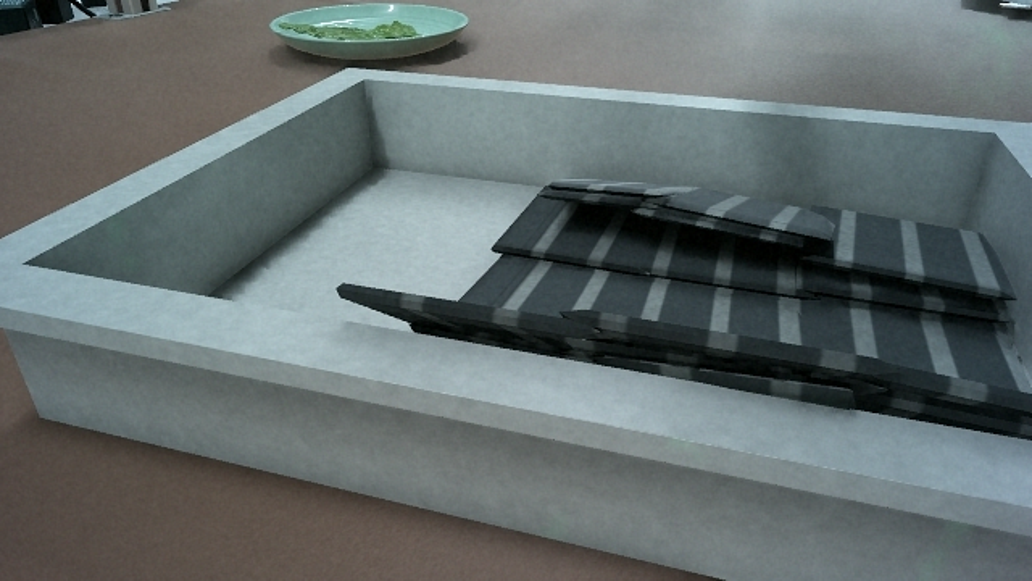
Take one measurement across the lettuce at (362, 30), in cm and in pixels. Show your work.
True size ~ 11.4 cm
Endpoints: (295, 31), (414, 30)
Apparent size = sqrt((414 - 295)**2 + (31 - 30)**2) = 119 px
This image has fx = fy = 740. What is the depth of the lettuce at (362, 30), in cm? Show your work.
Distance = focal length * true size / apparent size = 740 * 11.4 / 119 = 70.9 cm
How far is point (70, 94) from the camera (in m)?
0.61
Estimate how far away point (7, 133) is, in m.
0.53
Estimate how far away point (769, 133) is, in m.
0.38
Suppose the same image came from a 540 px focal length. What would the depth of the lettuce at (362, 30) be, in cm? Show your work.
Distance = focal length * true size / apparent size = 540 * 11.4 / 119 = 51.7 cm
